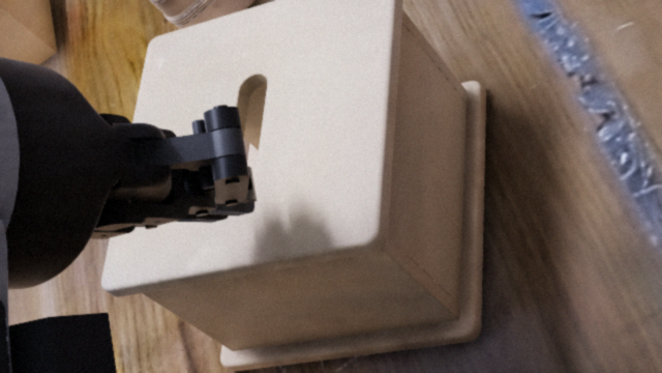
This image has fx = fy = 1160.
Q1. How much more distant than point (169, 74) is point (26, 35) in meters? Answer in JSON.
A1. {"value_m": 0.236}

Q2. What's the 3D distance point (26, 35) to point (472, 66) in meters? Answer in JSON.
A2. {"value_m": 0.355}

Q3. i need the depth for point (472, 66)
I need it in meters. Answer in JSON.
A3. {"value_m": 0.647}

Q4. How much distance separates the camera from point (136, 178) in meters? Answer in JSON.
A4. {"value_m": 0.379}

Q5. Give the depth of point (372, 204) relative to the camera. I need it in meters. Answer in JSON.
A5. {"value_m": 0.490}

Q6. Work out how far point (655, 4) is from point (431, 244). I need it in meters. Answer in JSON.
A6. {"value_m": 0.180}

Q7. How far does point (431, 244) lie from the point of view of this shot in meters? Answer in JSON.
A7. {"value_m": 0.550}

